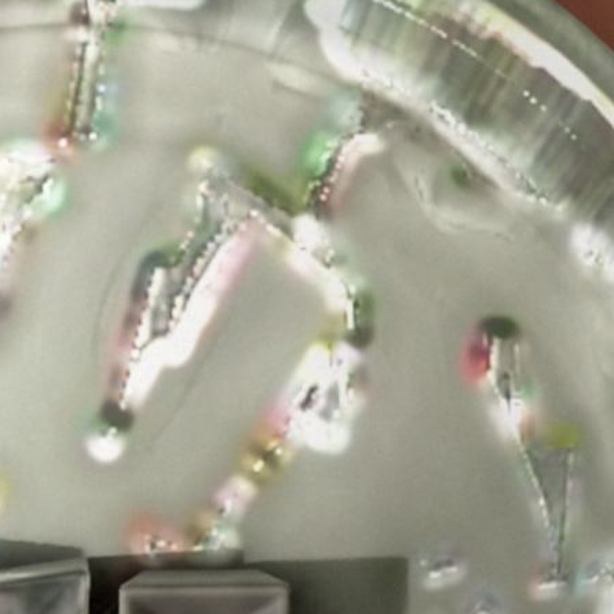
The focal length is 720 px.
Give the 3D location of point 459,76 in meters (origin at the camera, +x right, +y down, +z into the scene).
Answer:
(0.026, -0.038, 0.114)

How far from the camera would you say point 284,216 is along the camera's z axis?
0.373ft

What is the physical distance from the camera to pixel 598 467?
0.12 m

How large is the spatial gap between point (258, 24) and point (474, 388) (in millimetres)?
69

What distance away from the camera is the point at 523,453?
0.12 m

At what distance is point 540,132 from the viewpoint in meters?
0.11

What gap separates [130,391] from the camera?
10.7 centimetres

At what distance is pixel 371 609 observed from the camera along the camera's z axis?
11.1 centimetres

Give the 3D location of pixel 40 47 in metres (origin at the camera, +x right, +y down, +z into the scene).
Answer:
(-0.042, -0.044, 0.108)

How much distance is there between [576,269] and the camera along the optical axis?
0.12 metres

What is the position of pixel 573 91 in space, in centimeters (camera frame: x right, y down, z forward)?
(4.2, -3.4, 10.6)

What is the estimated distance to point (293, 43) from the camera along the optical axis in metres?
0.12

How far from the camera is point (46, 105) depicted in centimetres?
10.8

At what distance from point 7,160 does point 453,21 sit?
7.3 cm
